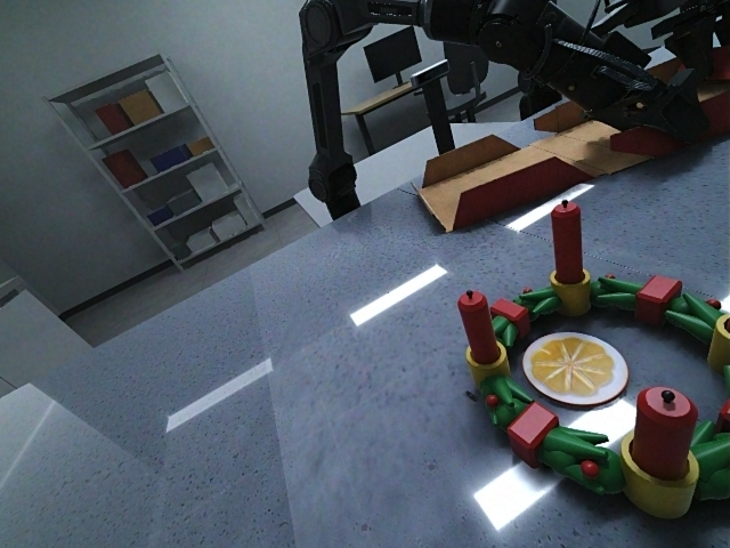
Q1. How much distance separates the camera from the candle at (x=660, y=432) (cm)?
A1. It's roughly 11.4cm from the lens.

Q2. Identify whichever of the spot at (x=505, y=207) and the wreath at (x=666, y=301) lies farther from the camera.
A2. The spot at (x=505, y=207) is further away.

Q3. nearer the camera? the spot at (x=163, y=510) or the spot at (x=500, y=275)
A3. the spot at (x=163, y=510)

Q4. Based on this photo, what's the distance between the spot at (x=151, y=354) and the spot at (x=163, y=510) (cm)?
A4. Best guess: 25.1cm.

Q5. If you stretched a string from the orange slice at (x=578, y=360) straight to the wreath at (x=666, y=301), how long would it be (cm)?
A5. Best guess: 6.0cm.

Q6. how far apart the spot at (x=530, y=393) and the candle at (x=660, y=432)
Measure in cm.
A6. roughly 9.1cm

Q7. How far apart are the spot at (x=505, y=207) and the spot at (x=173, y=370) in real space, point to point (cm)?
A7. About 43.3cm.

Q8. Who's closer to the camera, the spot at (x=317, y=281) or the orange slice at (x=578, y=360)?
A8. The orange slice at (x=578, y=360).

